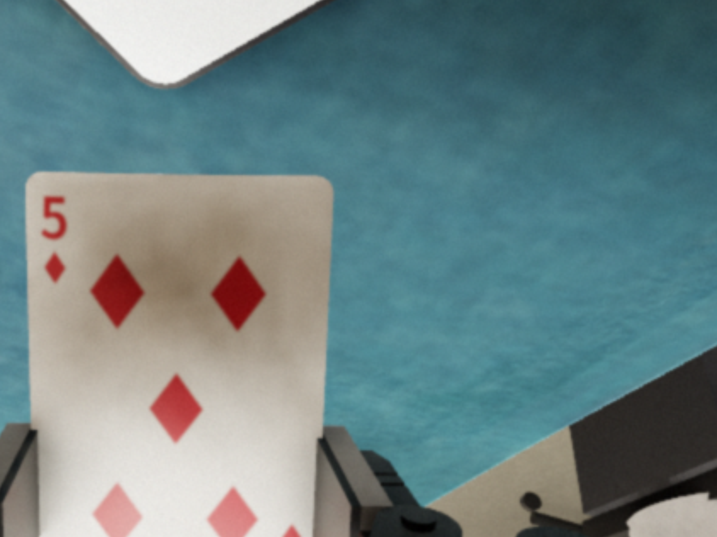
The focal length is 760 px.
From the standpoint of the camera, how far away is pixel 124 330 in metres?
0.133

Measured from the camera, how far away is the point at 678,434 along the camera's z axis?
23.66 inches

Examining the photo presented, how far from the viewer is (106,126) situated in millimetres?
317

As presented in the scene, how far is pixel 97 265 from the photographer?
130mm

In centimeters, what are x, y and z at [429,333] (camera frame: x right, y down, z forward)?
(3.4, 3.6, 44.9)

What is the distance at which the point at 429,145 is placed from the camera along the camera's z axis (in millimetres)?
331

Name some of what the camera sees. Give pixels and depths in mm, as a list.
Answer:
- playing card (143,478): 139 mm

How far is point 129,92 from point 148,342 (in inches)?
7.78

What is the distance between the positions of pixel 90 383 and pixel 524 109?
0.228 m

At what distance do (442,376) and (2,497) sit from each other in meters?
0.393

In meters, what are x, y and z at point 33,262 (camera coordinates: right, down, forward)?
(-0.059, -0.001, 0.129)

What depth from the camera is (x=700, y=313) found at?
0.428 m

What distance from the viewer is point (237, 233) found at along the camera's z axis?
0.441 feet

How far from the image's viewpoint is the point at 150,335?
13.4 cm
